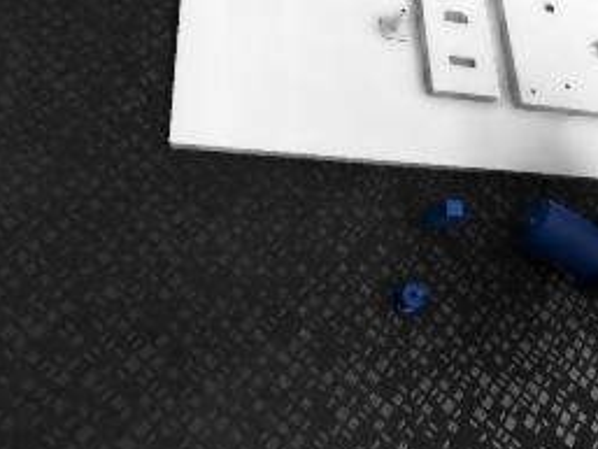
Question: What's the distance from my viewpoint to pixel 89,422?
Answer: 23.6 cm

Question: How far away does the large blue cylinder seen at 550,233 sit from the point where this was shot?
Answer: 28.2 cm

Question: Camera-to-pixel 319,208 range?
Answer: 29.3 cm

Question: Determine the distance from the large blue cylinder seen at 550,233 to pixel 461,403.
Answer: 10.9 cm

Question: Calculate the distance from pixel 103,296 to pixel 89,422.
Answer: 5.8 cm

